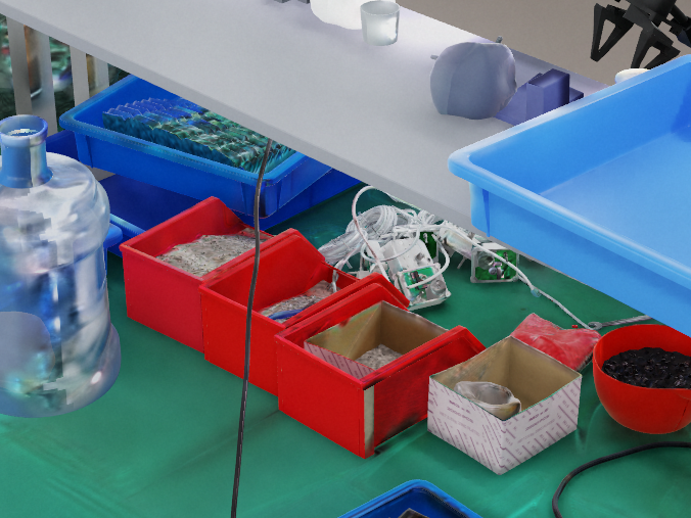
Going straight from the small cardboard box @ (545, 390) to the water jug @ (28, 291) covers 0.66 m.
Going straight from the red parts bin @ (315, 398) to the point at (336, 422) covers 0.04 m.
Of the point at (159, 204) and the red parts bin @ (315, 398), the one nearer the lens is the red parts bin @ (315, 398).
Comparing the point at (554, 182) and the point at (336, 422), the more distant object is the point at (336, 422).
